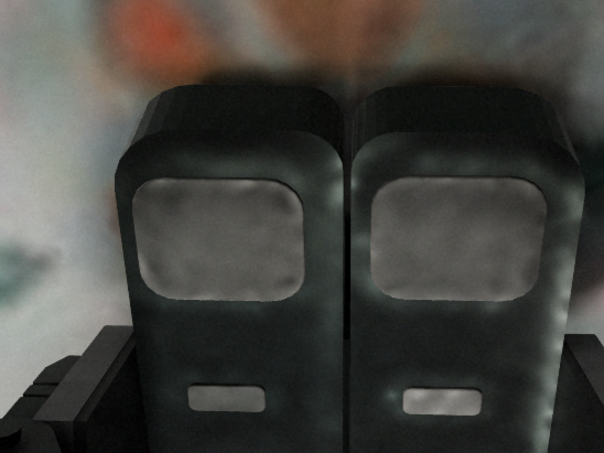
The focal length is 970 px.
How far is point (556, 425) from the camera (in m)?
0.141
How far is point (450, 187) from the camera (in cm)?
12.4
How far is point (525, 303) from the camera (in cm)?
13.3
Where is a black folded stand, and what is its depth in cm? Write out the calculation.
Position in the image: (205, 279)
Edge pixels: (129, 295), (569, 295)
Span in pixels = 569 - 129 = 440 px
Physical span ~ 6.1 cm
Distance = focal length * physical span / span in pixels = 970 * 6.1 / 440 = 13.4 cm
